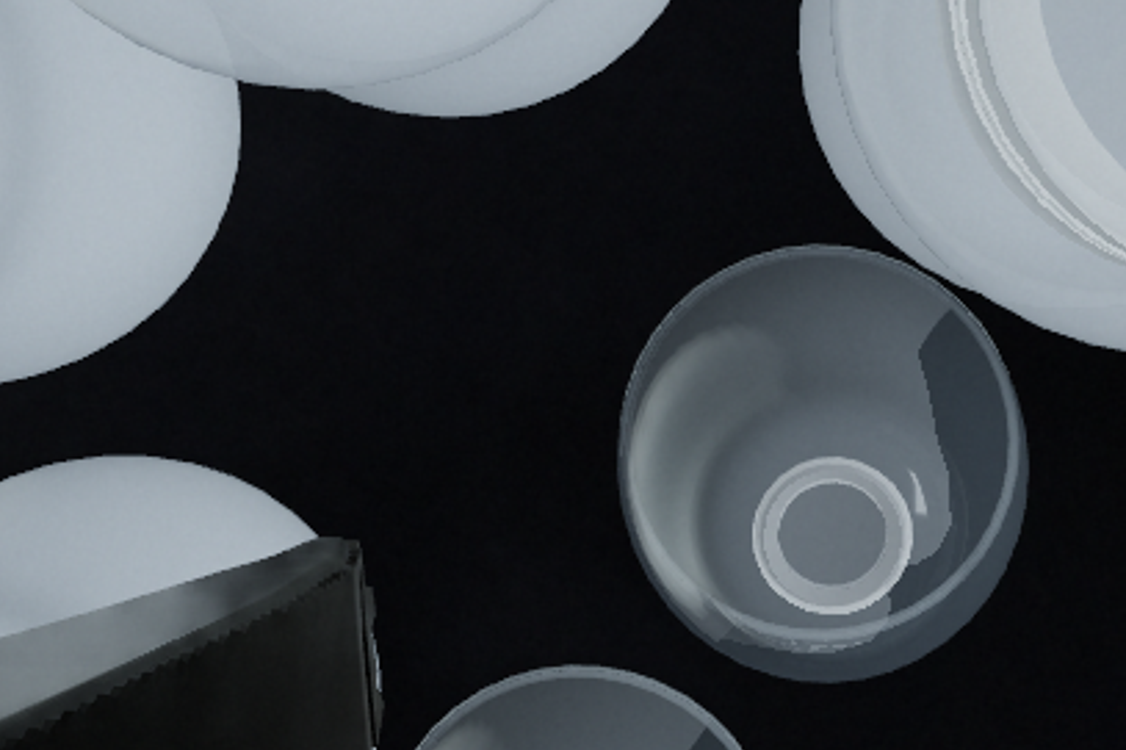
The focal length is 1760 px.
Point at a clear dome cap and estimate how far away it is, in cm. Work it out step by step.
Pixel: (870, 375)
Edges: (622, 514), (1020, 414)
Size in pixels = √((1020 − 622)² + (514 − 414)²) = 410 px
Actual size ≈ 4.0 cm
Depth = focal length × actual size ÷ size in pixels = 1760 × 4.0 ÷ 410 = 17.2 cm
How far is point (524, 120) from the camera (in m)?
0.19
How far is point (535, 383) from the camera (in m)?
0.20
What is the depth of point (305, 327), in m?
0.20
